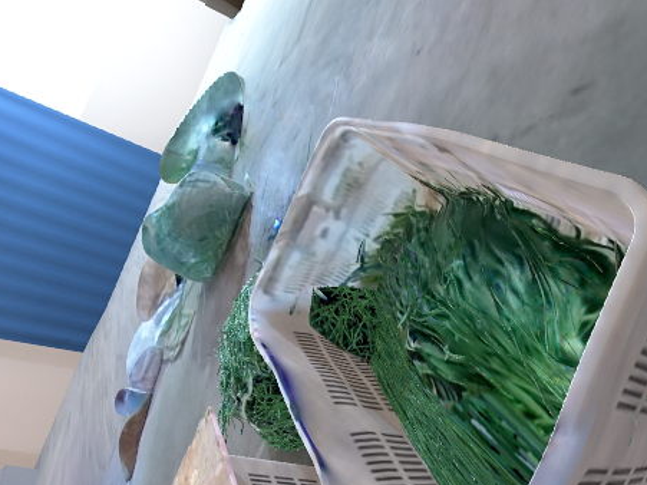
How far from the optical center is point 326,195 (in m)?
0.905

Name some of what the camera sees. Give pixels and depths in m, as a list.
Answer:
- white plastic crate (355, 468): 0.599 m

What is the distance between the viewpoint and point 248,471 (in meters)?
0.884

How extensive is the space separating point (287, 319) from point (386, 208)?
330 mm

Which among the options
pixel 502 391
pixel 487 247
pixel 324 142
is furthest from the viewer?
pixel 324 142

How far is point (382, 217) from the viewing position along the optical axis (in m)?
0.963

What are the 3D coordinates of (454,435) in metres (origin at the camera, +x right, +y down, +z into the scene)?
(0.178, 0.261, 0.581)

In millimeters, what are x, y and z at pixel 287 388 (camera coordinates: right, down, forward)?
(-56, 231, 696)

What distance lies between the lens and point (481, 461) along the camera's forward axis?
547mm

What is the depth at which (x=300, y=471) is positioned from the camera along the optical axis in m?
0.965

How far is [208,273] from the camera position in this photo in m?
2.309

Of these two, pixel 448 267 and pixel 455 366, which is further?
pixel 448 267

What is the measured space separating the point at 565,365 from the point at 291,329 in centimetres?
56.1

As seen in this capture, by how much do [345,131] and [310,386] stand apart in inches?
19.14

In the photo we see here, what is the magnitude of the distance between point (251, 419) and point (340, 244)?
1.810ft

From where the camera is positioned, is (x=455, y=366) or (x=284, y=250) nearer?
(x=455, y=366)

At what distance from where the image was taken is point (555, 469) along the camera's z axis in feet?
1.045

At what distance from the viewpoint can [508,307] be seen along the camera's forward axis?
1.889 feet
